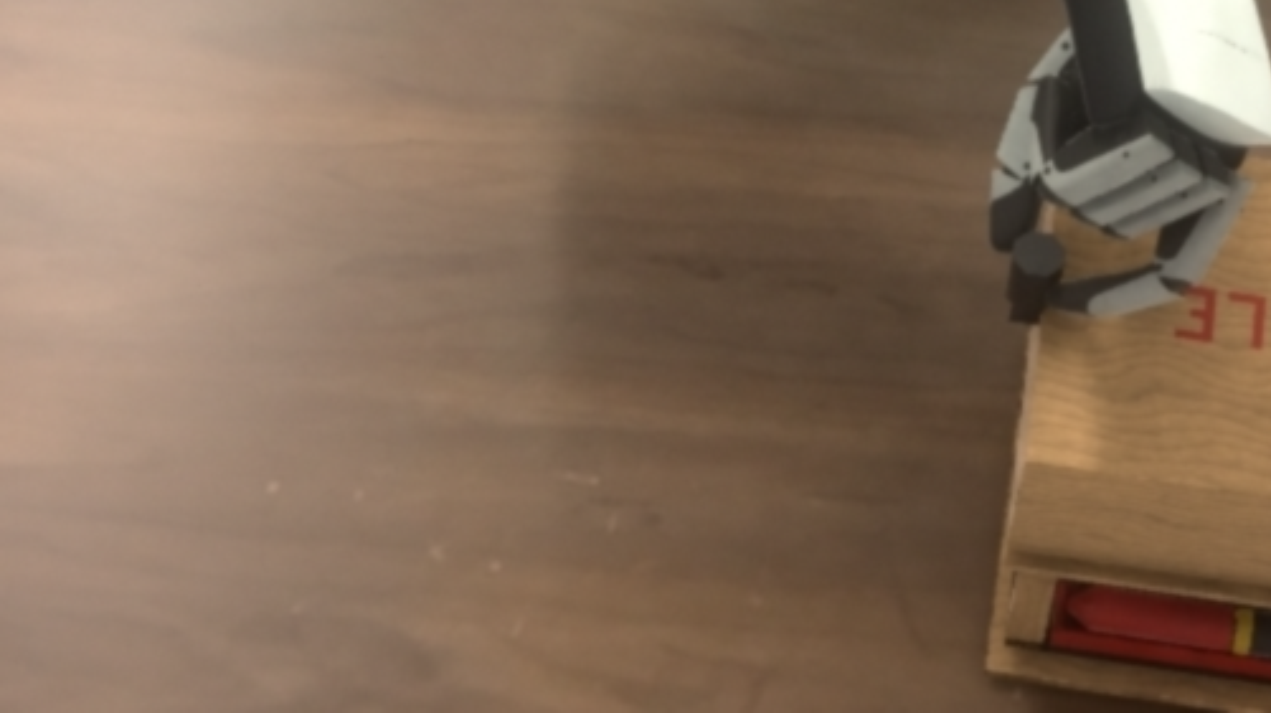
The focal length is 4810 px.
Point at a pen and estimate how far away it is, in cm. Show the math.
Location: (1114, 617)
Endpoints: (1068, 603), (1235, 629)
Size in pixels = √((1235 − 1068)² + (629 − 603)²) = 169 px
Actual size ≈ 6.7 cm
Depth = focal length × actual size / size in pixels = 4810 × 6.7 / 169 = 190.7 cm
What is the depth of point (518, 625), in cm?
191.1
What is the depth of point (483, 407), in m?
1.968
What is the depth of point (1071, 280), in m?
1.816
